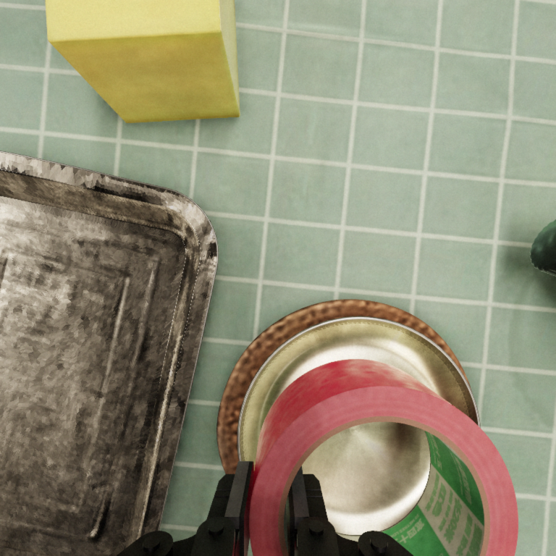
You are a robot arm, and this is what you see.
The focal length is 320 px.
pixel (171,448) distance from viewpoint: 18.1 cm.
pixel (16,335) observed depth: 19.8 cm.
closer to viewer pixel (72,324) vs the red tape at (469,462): The red tape at (469,462).
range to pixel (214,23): 13.2 cm.
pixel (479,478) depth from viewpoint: 12.1 cm.
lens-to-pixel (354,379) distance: 13.2 cm.
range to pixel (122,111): 18.7 cm.
